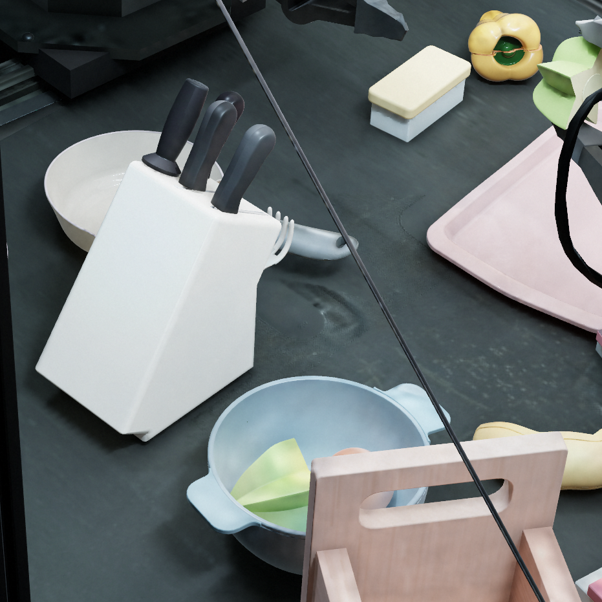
Is the spot at <577, 564> at less than 40 centimetres from the camera? Yes or no?
Answer: No
Depth estimate for the yellow orange bell pepper at <500, 69>, please. Reply in plain English.
Answer: Around 137.4 centimetres.
Pick the farther one: the spot at <205, 450> or the spot at <97, 66>. Reply in plain English.
Answer: I'd go with the spot at <97, 66>.
How far is the toy kitchen knife at <200, 161> from the yellow orange bell pepper at <500, 69>? Reply in plain English.
Answer: Approximately 38.2 centimetres.
